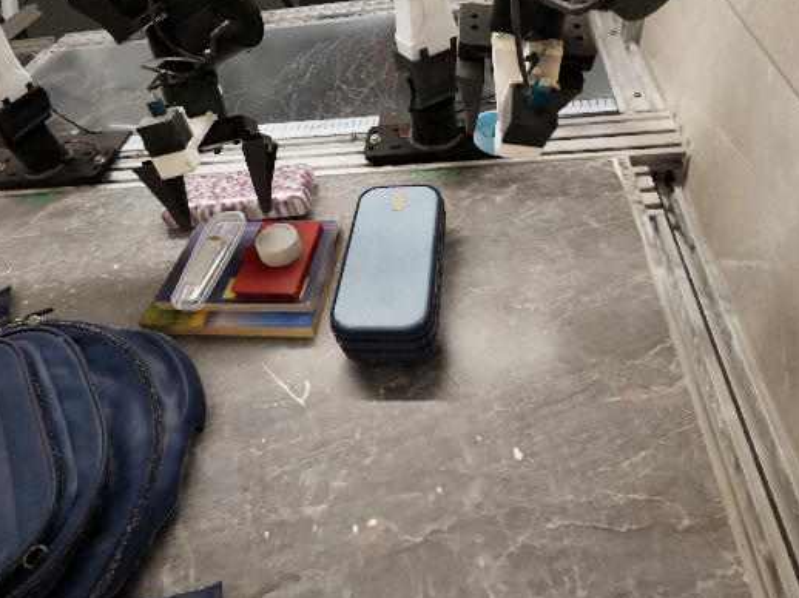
Guess how far the white cylinder is from the lens. Approximately 21.4 inches.
Guess how far the clear plastic case at <232, 228> is from the lens. Approximately 24.0 inches.
Guess how far the dark blue book at <221, 295> is from the lens. Approximately 22.1 inches.
Guess how far the blue pencil case at <363, 312> is from the lens. Approximately 18.9 inches.
Guess how far the red notebook is from the lens. Approximately 21.5 inches.
I need the width of the white cylinder. Approximately 1.7 inches.
Give me the width of the blue pencil case at <363, 312>, please. Approximately 4.1 inches.
